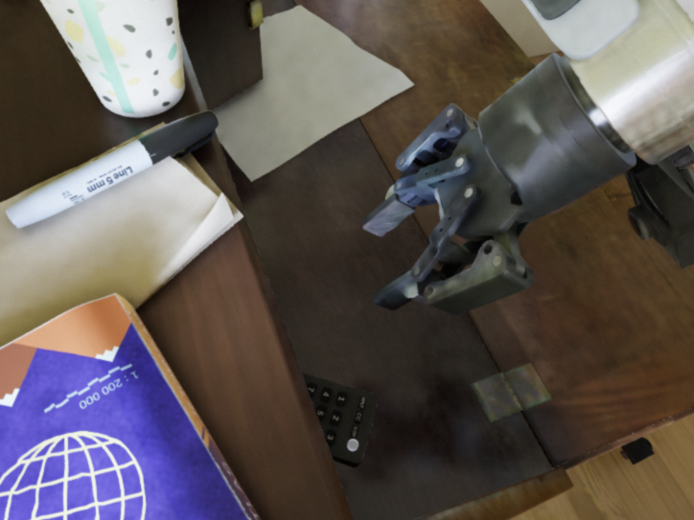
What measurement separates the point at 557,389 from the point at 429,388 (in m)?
0.14

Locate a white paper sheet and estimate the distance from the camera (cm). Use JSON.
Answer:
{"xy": [283, 112], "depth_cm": 75.0}

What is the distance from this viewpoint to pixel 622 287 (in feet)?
2.10

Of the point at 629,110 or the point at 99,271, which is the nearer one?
the point at 629,110

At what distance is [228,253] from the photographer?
1.038 feet

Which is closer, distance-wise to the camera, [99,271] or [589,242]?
[99,271]

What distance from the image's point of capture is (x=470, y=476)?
50.2 cm

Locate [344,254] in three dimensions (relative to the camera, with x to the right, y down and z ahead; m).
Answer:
(-0.003, -0.007, 0.629)

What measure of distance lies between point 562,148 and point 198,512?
236 mm

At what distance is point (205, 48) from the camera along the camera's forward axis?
657 mm

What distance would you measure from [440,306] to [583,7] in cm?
16.9

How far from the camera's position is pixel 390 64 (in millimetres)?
832

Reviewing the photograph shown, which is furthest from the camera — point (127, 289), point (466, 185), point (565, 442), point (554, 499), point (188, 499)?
point (554, 499)

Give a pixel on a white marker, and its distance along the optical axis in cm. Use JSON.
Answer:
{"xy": [66, 197], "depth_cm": 31.1}

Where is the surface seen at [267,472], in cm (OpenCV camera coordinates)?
(-3.7, 10.1, 25.1)

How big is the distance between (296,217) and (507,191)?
0.38 metres

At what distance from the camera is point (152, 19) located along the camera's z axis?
31.5cm

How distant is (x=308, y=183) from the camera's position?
68.4cm

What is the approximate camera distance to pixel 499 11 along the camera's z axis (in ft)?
6.29
